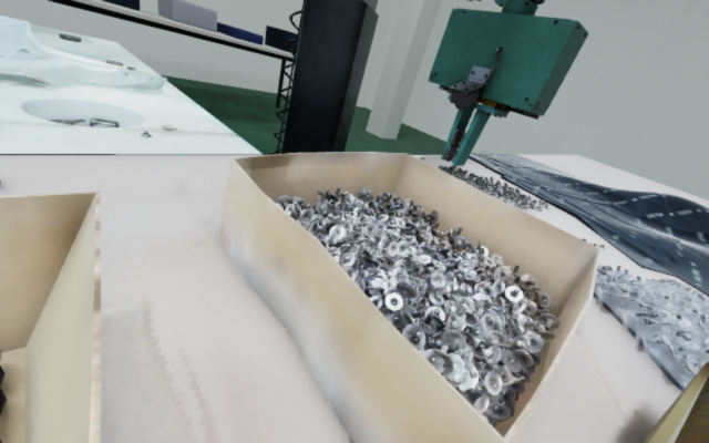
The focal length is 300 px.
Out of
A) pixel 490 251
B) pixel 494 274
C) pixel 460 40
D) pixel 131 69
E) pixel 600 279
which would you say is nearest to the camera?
pixel 494 274

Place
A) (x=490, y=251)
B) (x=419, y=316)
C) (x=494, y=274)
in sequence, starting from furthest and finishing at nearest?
(x=490, y=251) > (x=494, y=274) > (x=419, y=316)

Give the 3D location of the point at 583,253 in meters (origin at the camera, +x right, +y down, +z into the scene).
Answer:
(0.130, 0.018, 0.171)

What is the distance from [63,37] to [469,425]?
29.67 inches

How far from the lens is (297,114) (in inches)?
29.57

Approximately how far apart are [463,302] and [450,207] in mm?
95

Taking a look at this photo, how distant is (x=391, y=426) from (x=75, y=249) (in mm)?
104

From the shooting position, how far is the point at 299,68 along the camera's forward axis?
70.6 cm

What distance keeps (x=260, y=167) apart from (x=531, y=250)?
173 millimetres

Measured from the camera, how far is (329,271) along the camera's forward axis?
0.104m

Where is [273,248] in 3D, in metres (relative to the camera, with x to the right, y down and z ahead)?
(-0.035, 0.012, 0.129)

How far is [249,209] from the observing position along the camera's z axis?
0.139 meters

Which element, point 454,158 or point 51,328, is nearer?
point 51,328

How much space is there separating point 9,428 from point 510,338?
0.184m

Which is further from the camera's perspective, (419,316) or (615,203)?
(615,203)

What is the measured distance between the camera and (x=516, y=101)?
33.6 cm

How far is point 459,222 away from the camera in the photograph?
0.728 feet

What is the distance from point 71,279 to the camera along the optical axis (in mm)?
79

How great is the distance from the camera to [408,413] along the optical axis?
0.082 metres

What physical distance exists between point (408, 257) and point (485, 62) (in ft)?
1.019

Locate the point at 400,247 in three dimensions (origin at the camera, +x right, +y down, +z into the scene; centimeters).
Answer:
(2.6, 1.5, 17.2)

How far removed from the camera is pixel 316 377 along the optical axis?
0.367 feet

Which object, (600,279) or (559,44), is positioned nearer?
(600,279)
